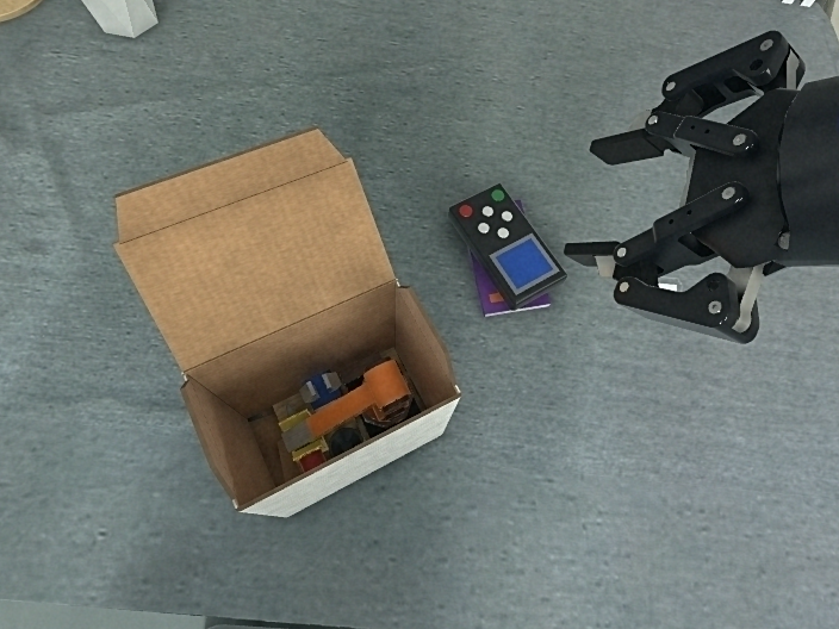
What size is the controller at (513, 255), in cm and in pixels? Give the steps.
Actual size ≈ 11.5 cm
Edges: (472, 195), (541, 295)
Size in pixels = √((541 − 472)² + (295 − 195)²) = 121 px
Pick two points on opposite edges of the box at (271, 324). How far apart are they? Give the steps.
Actual size ≈ 13.3 cm
Edges: (178, 365), (393, 272)
Size in pixels = √((393 − 178)² + (365 − 272)²) = 234 px
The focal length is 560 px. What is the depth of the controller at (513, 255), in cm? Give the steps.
Depth = focal length × actual size / size in pixels = 560 × 11.5 / 121 = 53.2 cm
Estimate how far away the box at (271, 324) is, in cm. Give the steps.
Depth = focal length × actual size / size in pixels = 560 × 13.3 / 234 = 31.8 cm
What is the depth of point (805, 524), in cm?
46.0
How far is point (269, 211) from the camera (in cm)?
31.7
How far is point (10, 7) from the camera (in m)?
0.60
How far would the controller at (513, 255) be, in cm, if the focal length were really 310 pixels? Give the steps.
Depth = focal length × actual size / size in pixels = 310 × 11.5 / 121 = 29.5 cm
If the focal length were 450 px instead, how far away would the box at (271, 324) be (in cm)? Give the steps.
Depth = focal length × actual size / size in pixels = 450 × 13.3 / 234 = 25.6 cm
